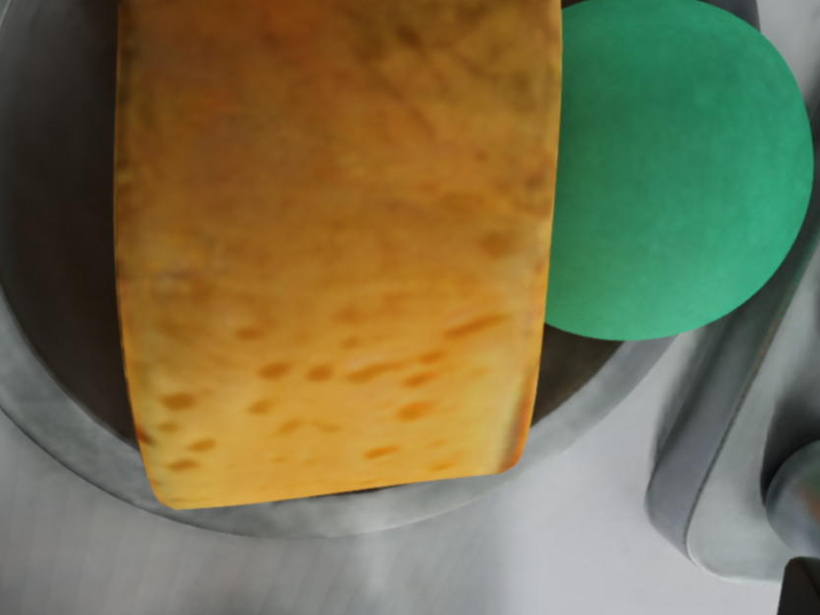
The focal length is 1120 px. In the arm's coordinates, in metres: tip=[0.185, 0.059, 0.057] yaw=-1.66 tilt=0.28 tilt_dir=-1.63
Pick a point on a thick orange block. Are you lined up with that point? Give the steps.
Thick orange block: pixel (335, 100)
Where the gripper would land: (225, 362)
Error right in the image ≈ 0.016 m
Error up in the image ≈ 0.033 m
Image right, in the arm's axes = (cos(yaw), sin(yaw)) = (cos(-1.66), sin(-1.66)) = (-0.089, -0.996)
Image up, in the arm's axes = (-sin(yaw), cos(yaw)) = (0.996, -0.089)
Move = error right · image right + error up · image up = 0.016 · (-0.089, -0.996) + 0.033 · (0.996, -0.089) = (0.031, -0.019) m
Goal = tip + move = (0.185, 0.059) + (0.031, -0.019) = (0.216, 0.040) m
Distance to move = √(0.031² + (-0.019)²) = 0.036 m
Lined up (within 0.02 m)? 0.036 ≥ 0.02, so no
